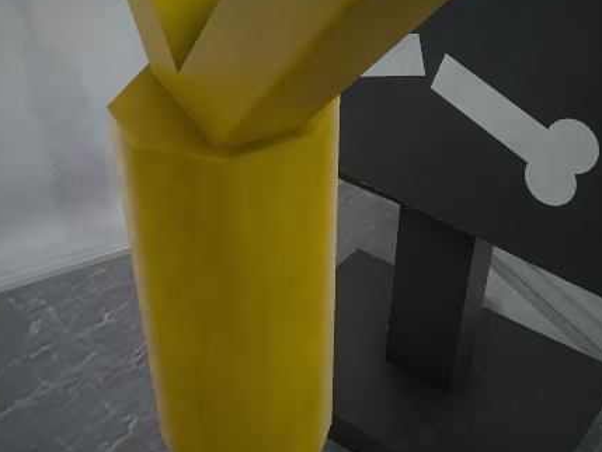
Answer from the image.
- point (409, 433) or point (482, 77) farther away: point (409, 433)
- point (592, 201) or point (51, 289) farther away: point (51, 289)
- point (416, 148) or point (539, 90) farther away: point (416, 148)
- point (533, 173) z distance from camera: 230 millimeters
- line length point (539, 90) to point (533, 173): 24 millimeters
